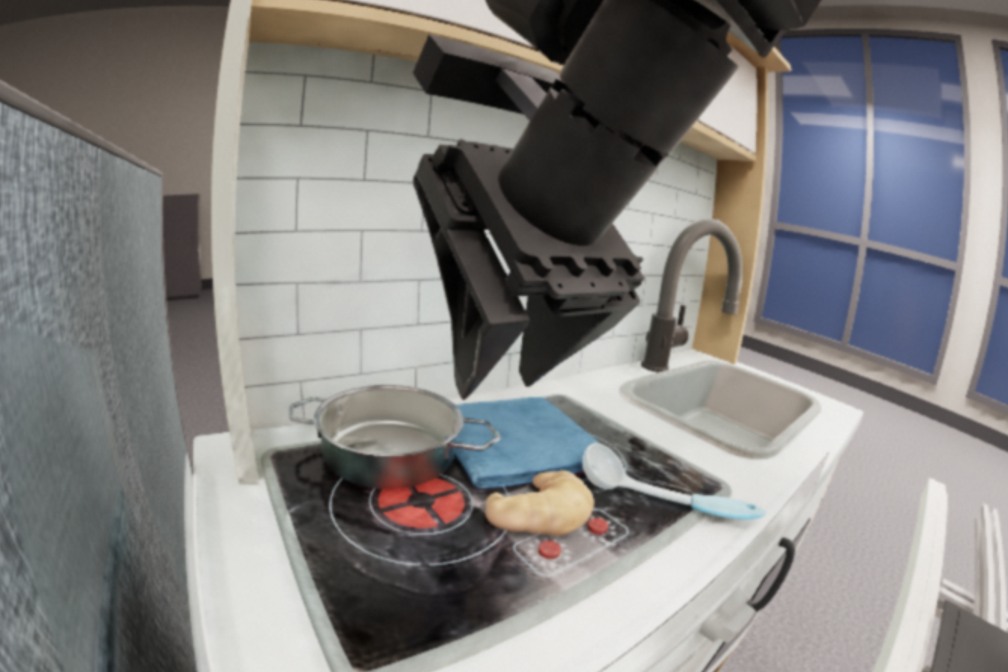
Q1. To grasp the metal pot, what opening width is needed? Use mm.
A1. Somewhere near 113 mm.

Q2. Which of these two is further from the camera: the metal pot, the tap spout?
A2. the tap spout

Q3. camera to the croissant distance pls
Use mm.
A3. Roughly 226 mm.

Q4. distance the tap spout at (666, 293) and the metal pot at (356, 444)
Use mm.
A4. Approximately 384 mm.

